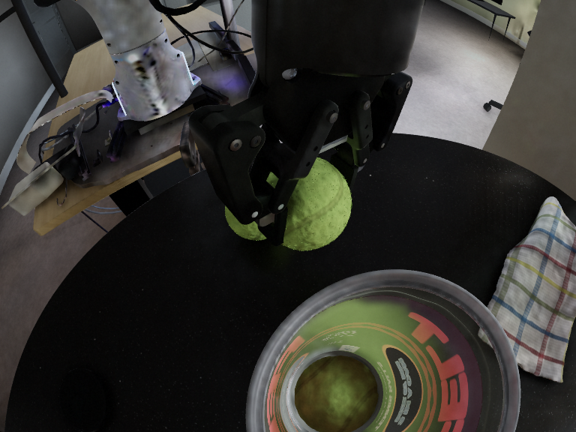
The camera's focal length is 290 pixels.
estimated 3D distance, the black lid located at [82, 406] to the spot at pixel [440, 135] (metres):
1.837
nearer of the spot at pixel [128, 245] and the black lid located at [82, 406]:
black lid located at [82, 406]
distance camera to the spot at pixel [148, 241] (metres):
0.344
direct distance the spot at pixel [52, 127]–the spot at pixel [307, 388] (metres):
0.884
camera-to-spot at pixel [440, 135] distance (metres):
1.502
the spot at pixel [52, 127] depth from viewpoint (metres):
0.611
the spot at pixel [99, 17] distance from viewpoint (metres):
0.313
